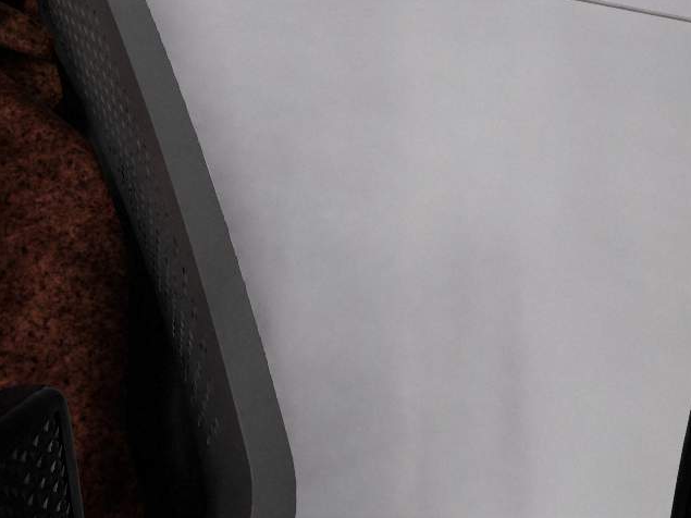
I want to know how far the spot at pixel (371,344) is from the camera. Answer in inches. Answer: 14.2in
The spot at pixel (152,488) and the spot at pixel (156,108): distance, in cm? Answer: 15.6cm
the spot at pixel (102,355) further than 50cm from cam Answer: no
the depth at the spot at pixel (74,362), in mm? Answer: 232mm
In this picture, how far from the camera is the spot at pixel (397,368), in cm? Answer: 35.8cm
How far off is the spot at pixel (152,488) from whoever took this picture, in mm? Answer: 277mm
